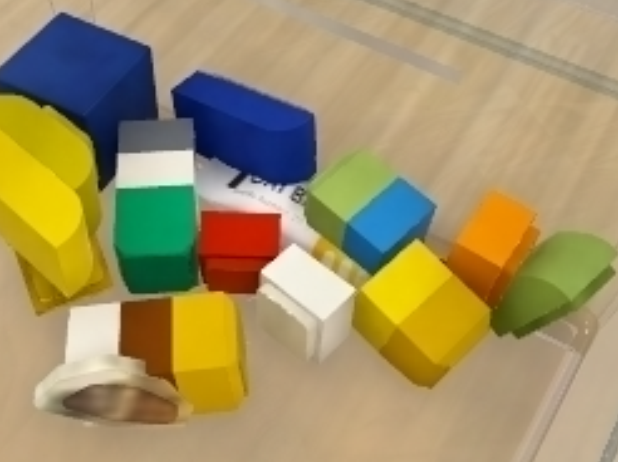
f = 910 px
[request] How wide must the gripper open to fit around the green white grey block at (146, 229)?
[reply] Somewhere near 3.3 centimeters.
[request] Please work out how wide the long blue block at (229, 126) is.
[reply] roughly 3.5 centimeters
[request] How long is the green white grey block at (146, 229) in reality?
[reply] Around 7.6 centimeters long.
[request] What's the camera depth reading for the green toy block at (548, 274)?
[reply] Looks like 32.7 centimeters.
[request] The long blue block at (229, 126) — real length?
[reply] close to 6.9 centimeters
[request] What's the distance to the red block at (229, 234) from the camera position?
[reply] Close to 35.7 centimeters.
